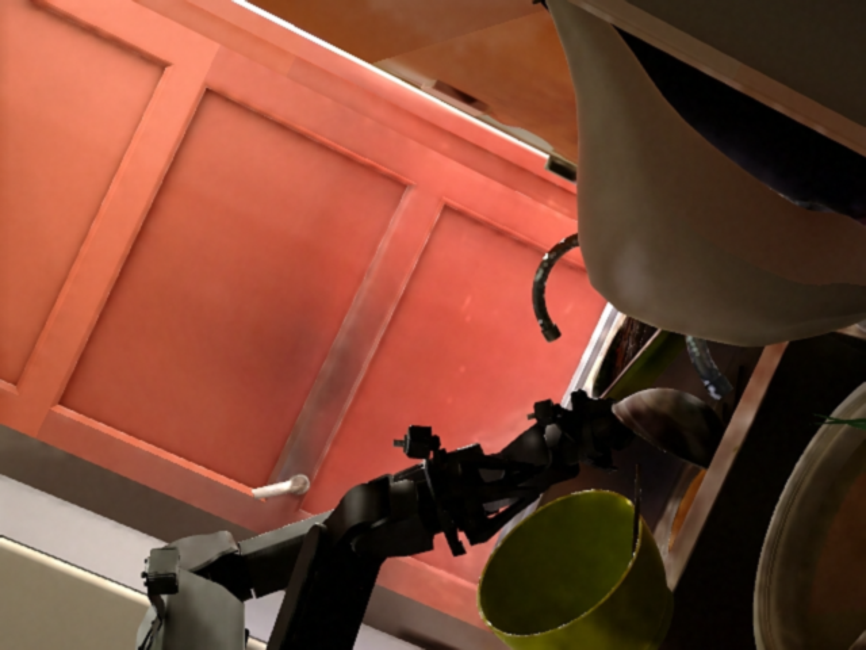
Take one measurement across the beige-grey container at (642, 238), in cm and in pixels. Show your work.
Actual size ≈ 14.1 cm
Edges: (599, 293), (715, 147)
Apparent size = √((715 - 599)² + (293 - 147)²) = 186 px
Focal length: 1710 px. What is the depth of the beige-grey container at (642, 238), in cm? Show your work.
Distance = focal length · actual size / apparent size = 1710 · 14.1 / 186 = 129.6 cm
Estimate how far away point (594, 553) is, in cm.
200.3
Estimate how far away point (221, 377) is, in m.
3.257
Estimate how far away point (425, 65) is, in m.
2.201
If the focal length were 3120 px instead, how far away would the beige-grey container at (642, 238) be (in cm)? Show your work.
Distance = focal length · actual size / apparent size = 3120 · 14.1 / 186 = 236.5 cm
